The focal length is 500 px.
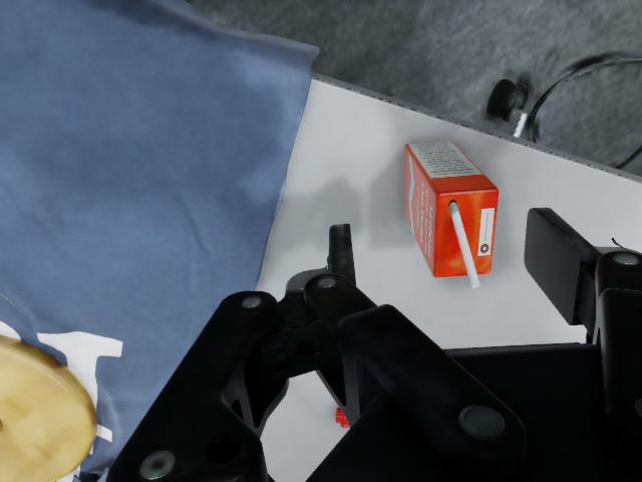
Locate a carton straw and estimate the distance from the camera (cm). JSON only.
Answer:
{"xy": [459, 231], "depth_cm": 24.5}

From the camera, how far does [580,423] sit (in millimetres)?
80

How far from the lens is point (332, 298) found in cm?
11.6

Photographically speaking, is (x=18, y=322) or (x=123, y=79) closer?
(x=123, y=79)

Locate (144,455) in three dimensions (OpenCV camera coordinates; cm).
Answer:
(-2.8, 3.4, 7.9)

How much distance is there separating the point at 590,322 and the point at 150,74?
10.48 inches

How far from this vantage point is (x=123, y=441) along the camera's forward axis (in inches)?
16.70

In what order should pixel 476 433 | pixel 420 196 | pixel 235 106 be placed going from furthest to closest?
pixel 235 106
pixel 420 196
pixel 476 433

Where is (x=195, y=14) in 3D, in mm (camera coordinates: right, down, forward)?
(-84, -150, 334)

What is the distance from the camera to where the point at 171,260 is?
0.35m

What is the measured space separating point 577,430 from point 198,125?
0.28 meters

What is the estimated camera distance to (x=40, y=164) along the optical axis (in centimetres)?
32.0

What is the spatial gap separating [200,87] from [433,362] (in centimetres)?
25.9

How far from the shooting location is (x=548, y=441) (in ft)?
0.25

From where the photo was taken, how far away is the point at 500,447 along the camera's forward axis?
0.07m

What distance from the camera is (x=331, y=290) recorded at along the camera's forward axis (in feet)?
0.39

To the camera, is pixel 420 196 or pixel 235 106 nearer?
pixel 420 196

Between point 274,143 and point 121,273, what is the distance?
0.15 meters
